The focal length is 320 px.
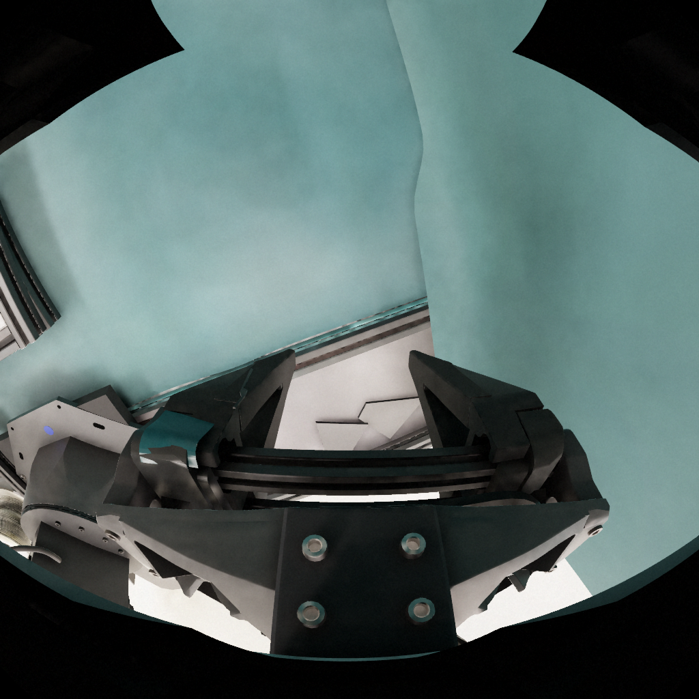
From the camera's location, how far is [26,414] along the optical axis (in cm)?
18.0

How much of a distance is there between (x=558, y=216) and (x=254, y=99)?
20.2 centimetres

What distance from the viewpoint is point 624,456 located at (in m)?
0.139

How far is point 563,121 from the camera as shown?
108mm

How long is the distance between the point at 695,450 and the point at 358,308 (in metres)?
0.257

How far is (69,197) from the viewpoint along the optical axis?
15.1 cm

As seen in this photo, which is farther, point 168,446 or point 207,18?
point 207,18

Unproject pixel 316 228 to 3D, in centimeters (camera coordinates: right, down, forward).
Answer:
(-2.4, -8.9, 22.6)

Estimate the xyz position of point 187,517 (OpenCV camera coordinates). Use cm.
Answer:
(-3.7, 3.9, 6.2)

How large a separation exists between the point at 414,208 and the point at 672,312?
198 mm

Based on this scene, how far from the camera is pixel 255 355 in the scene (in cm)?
26.1

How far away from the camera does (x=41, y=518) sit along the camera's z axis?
5.86 inches

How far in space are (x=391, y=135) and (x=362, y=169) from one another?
36 mm

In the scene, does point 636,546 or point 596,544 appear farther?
point 596,544

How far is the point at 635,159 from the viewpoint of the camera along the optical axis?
8.3 cm

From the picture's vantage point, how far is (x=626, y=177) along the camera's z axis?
9.2cm

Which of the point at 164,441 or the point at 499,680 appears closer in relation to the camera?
the point at 499,680
